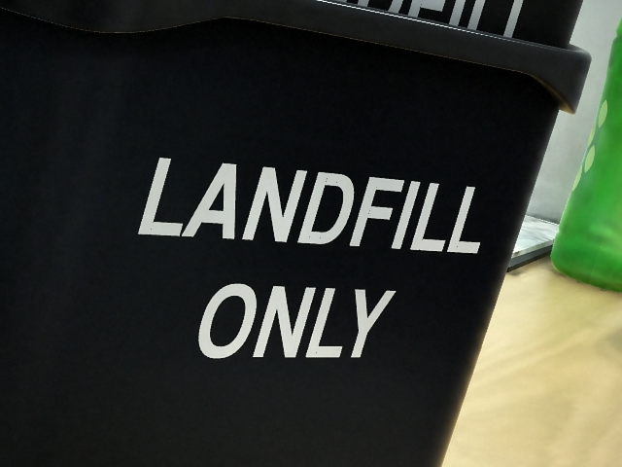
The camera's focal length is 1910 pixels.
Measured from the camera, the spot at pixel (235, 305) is 0.439 m away.
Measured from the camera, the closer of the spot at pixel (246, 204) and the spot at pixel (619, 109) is the spot at pixel (246, 204).
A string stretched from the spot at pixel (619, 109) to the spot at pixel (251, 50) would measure 0.733 m.
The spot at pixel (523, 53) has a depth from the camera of 0.469 m.
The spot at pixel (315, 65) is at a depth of 0.429 m.
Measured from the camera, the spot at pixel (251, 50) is 0.415 m away.
